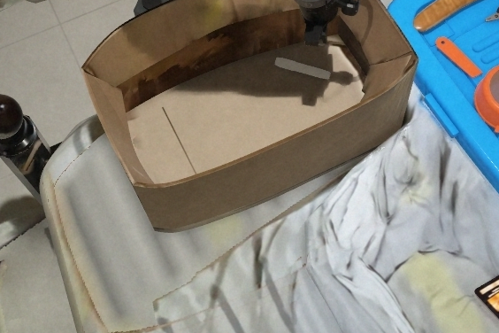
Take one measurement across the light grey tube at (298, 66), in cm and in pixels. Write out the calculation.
Real span ≈ 11.9 cm
Opposite edges: (275, 60), (329, 76)
Span in the image = √((329 - 275)² + (76 - 60)²) = 56 px
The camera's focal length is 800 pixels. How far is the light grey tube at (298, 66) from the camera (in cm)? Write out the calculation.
Depth = focal length · real span / span in the image = 800 · 11.9 / 56 = 170.0 cm
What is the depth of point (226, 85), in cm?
166.7
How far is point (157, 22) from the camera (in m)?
1.477
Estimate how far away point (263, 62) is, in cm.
169.5
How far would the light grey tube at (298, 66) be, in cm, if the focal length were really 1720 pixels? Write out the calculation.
Depth = focal length · real span / span in the image = 1720 · 11.9 / 56 = 365.5 cm
